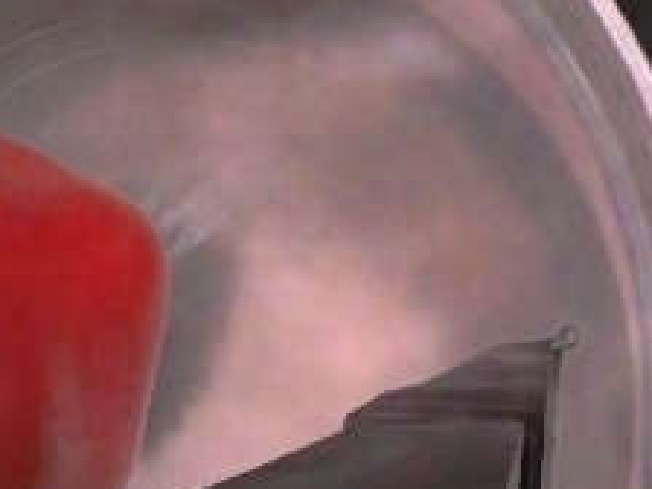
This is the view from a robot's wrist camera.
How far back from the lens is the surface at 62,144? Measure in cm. 15.2 cm
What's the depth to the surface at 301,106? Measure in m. 0.147 m
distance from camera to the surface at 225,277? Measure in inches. 5.7 in
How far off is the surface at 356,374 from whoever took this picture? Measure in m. 0.141 m
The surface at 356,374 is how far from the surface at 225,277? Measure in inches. 0.7 in
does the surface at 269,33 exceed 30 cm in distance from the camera no
